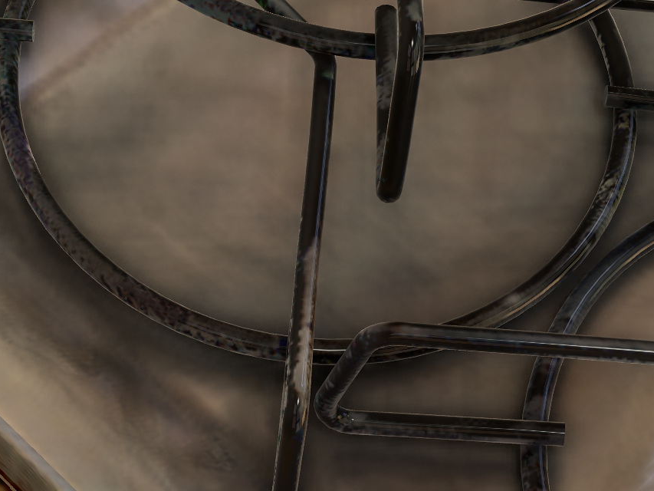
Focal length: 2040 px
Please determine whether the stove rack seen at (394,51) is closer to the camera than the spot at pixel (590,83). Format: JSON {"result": true}
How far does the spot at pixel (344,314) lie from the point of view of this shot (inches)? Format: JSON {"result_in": 16.2}
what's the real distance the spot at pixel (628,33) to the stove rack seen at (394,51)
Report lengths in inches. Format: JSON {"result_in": 3.7}
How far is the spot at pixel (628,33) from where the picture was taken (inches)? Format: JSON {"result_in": 17.9}
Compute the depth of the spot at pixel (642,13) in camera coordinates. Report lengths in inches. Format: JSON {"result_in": 18.0}
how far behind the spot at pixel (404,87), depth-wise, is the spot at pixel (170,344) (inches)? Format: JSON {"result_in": 2.6}
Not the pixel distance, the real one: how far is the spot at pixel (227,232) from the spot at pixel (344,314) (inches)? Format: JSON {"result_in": 1.2}
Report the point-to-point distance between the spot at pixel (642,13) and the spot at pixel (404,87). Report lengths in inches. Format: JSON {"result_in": 5.2}
